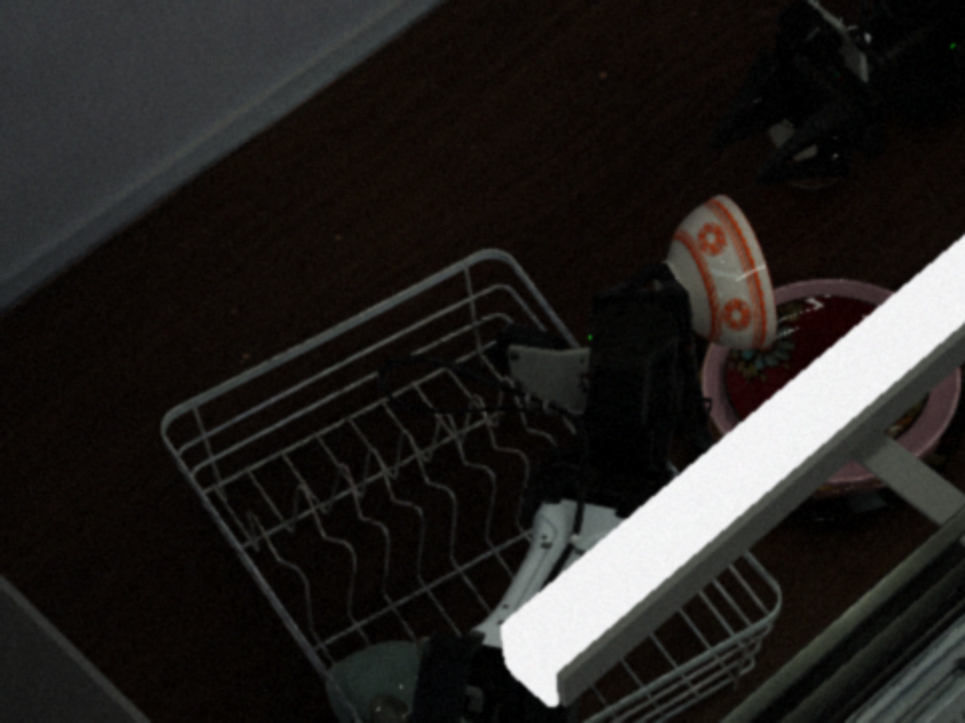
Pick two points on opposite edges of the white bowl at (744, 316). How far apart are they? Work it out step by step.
Actual size: about 10.6 cm
Edge pixels: (692, 211), (754, 347)
Apparent size = sqrt((754 - 692)^2 + (347 - 211)^2) = 149 px
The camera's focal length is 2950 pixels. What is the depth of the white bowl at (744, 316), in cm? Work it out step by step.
Depth = focal length * actual size / apparent size = 2950 * 10.6 / 149 = 209.9 cm
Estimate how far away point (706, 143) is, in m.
2.511
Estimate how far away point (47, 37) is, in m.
2.324
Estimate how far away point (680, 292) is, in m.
2.020
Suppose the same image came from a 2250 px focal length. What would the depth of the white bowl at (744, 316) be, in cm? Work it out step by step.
Depth = focal length * actual size / apparent size = 2250 * 10.6 / 149 = 160.1 cm
